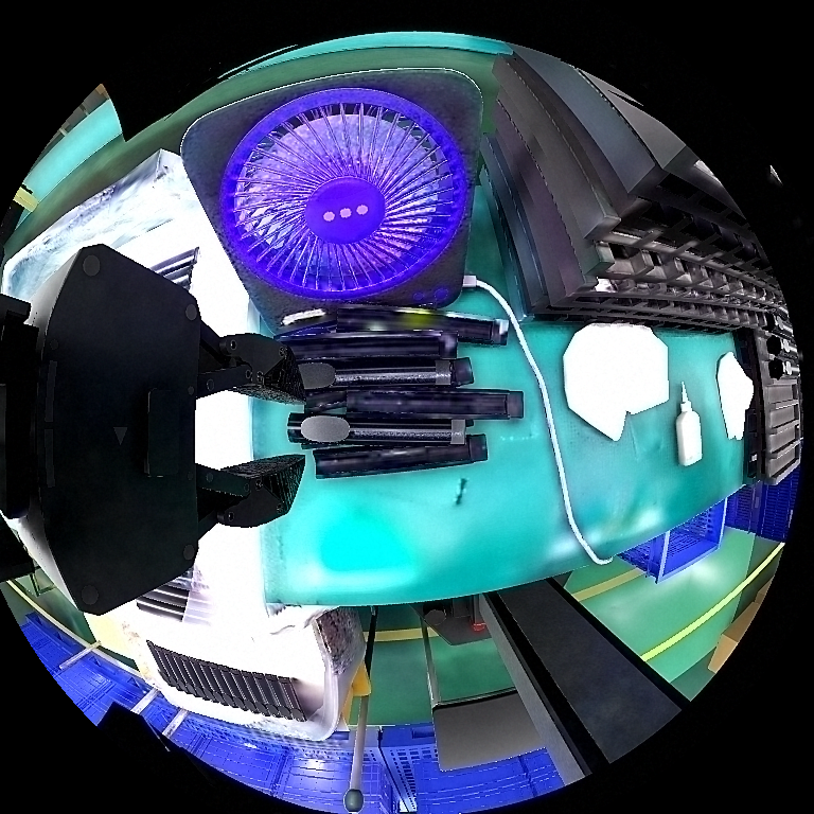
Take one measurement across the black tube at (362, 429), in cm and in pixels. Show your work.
Physical size ≈ 13.0 cm
Edges: (287, 427), (466, 434)
Size in pixels = √((466 − 287)² + (434 − 427)²) = 179 px
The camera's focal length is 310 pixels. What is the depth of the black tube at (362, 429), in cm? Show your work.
Depth = focal length × physical size / size in pixels = 310 × 13.0 / 179 = 22.5 cm
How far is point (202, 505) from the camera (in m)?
0.097
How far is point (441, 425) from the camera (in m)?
0.216
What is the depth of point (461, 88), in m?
0.089
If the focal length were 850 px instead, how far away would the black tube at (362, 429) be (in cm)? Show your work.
Depth = focal length × physical size / size in pixels = 850 × 13.0 / 179 = 61.7 cm
